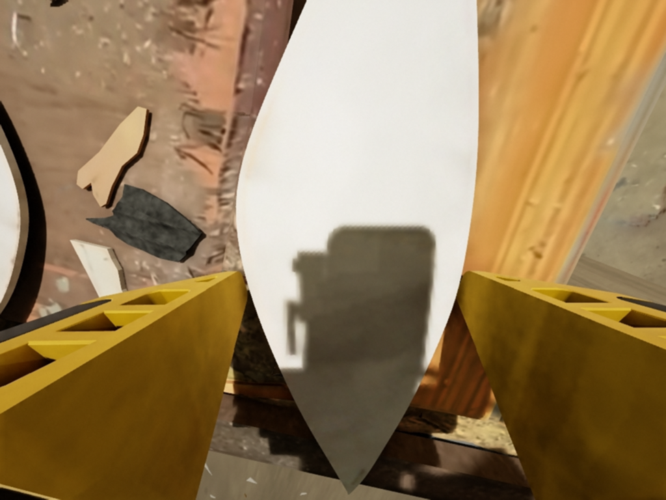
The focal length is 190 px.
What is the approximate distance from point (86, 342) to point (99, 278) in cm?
11.1

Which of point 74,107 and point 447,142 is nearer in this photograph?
point 447,142

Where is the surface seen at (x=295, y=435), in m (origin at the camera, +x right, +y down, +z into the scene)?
(-0.021, 0.106, 0.111)

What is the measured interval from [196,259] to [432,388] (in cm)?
14.1

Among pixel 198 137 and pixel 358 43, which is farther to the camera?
pixel 198 137

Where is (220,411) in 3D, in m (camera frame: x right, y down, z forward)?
(-0.066, 0.095, 0.115)

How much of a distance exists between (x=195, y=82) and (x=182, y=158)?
0.107 ft

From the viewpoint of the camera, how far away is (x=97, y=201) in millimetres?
96

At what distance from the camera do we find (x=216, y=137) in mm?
89

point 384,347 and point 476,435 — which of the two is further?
point 476,435

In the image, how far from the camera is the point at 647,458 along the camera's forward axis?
0.104ft

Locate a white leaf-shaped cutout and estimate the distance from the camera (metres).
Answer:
[342,191], 0.071 metres

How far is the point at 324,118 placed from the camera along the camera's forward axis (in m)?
0.066

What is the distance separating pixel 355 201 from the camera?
0.072 meters

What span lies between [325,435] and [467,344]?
3.22 inches

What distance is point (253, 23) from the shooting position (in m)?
0.082

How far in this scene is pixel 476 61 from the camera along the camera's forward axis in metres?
0.063

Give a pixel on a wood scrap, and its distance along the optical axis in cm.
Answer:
[124,152], 9.0 cm

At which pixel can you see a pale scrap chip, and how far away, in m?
[103,259], 0.102 m

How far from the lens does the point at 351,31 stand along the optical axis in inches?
2.41
